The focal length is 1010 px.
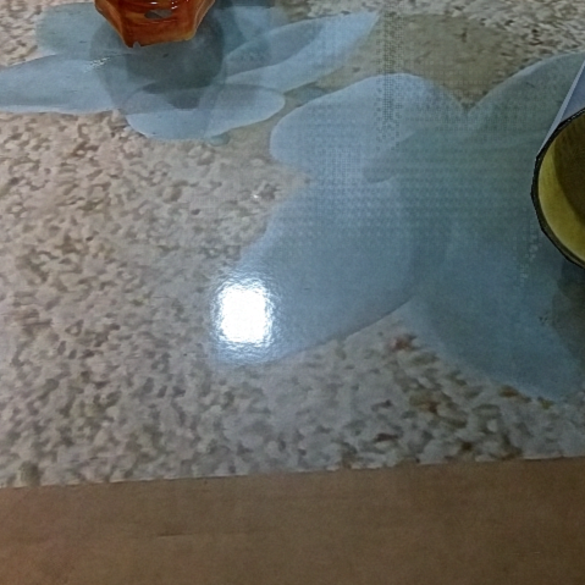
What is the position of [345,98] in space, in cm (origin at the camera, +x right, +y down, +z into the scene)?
(2.5, -9.1, 47.3)

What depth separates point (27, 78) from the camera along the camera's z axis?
1.630 ft

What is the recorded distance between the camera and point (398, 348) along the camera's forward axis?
1.157ft

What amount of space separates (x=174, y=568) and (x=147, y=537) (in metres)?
0.014

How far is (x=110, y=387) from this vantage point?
34.4 cm

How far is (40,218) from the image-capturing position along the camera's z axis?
41.5cm

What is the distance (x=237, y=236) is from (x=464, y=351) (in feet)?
0.344

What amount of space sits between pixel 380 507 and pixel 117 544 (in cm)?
7.9

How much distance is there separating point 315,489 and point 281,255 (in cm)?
11.0

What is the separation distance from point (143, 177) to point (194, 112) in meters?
0.053

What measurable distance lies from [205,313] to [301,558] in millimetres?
109

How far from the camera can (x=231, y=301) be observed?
1.226 feet

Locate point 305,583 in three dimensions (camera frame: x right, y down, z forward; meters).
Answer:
(0.004, 0.082, 0.287)

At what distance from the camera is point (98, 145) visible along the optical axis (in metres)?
0.451

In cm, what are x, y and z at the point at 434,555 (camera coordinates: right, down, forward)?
(4.1, 7.5, 29.2)

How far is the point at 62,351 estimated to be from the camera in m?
0.358

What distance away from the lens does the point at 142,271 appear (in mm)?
388

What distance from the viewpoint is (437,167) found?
429mm
